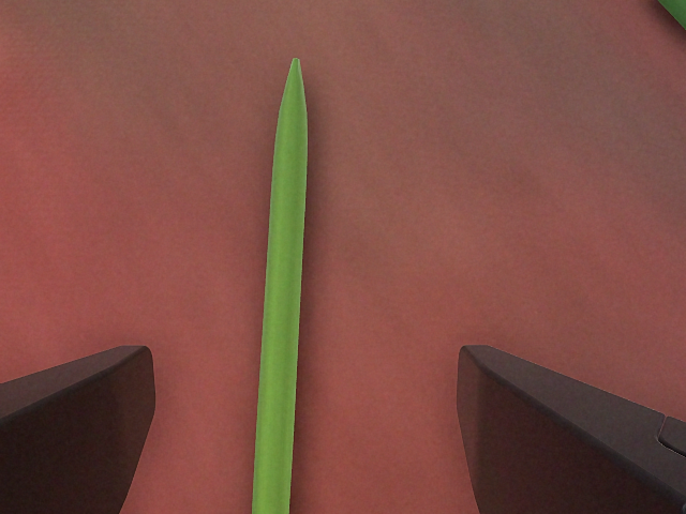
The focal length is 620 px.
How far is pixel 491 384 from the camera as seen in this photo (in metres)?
0.072

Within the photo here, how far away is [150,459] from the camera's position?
107 mm

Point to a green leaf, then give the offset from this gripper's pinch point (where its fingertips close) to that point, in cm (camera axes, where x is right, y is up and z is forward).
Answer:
(295, 149), offset (-0.4, 4.0, 2.9)

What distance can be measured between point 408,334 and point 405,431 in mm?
17

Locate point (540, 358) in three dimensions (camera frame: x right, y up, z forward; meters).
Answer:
(0.036, -0.018, 0.112)

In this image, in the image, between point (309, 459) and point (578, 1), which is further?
point (578, 1)

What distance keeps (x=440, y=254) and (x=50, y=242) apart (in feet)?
0.243

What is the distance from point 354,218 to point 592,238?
0.046 metres

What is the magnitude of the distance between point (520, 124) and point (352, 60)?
37mm

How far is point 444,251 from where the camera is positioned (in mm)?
118

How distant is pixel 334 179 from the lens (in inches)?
4.81

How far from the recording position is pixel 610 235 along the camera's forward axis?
0.391 ft

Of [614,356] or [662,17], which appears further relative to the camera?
[662,17]

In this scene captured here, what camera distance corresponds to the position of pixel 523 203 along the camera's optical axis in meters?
0.121

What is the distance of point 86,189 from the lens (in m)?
0.121

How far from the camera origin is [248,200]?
0.121m

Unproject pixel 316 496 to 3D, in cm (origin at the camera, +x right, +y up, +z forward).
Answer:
(-0.4, -4.1, 10.6)
